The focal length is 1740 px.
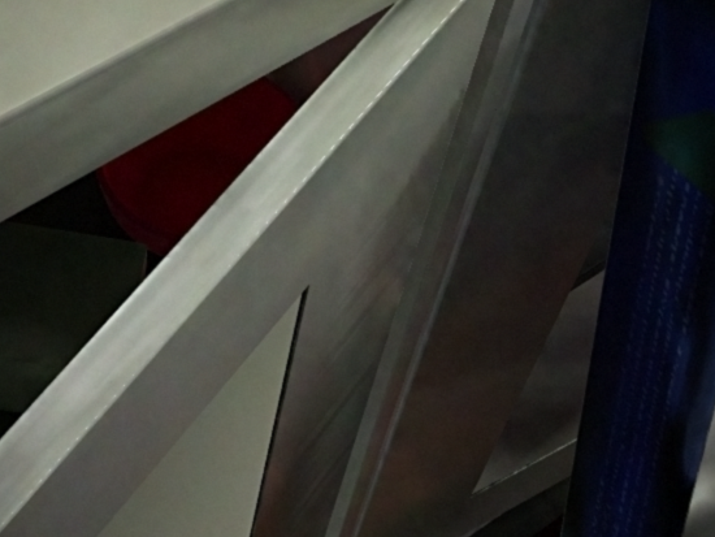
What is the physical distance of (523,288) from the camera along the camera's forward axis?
1.085 m

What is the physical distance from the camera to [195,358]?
626 mm

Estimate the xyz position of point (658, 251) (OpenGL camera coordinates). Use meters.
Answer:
(0.150, 0.008, -0.866)

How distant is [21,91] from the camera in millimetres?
542

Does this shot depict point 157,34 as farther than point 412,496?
No

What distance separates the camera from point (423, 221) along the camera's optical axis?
2.827 ft

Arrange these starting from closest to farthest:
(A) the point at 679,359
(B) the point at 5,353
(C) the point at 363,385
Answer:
(B) the point at 5,353
(A) the point at 679,359
(C) the point at 363,385

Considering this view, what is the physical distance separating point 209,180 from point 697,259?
0.271 meters

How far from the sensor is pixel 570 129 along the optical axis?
91.7 cm

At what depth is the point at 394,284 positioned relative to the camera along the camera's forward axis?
893 millimetres

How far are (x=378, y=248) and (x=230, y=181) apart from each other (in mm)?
169

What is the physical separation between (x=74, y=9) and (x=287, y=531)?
562mm

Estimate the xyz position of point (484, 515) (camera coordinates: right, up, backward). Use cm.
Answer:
(11.1, -21.6, -152.6)

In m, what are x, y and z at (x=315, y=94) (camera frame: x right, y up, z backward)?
(-0.015, 0.064, -0.635)

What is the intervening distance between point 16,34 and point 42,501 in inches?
5.91

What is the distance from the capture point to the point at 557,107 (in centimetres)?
88.4

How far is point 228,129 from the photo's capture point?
3.114ft

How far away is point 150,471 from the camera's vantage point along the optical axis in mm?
664

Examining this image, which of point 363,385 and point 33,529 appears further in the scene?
point 363,385

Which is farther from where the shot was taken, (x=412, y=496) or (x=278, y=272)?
(x=412, y=496)

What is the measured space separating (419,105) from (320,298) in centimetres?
10.1

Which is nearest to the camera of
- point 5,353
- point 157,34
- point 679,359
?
point 157,34

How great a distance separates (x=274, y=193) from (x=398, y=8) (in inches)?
3.84
